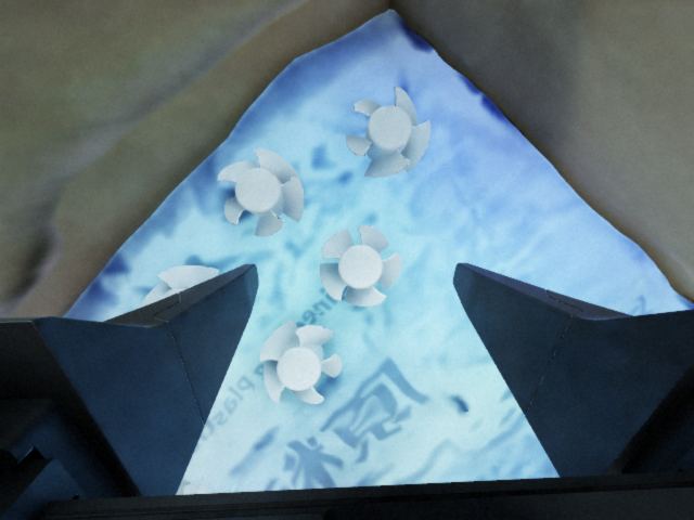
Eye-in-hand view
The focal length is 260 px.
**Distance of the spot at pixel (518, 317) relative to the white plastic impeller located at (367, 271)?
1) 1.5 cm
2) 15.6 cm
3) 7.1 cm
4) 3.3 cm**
3

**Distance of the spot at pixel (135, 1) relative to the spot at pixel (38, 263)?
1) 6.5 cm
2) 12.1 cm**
2

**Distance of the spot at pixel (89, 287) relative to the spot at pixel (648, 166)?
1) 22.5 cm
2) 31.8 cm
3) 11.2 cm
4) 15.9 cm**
2

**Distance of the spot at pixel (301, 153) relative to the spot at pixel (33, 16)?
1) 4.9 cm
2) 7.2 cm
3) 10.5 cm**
3

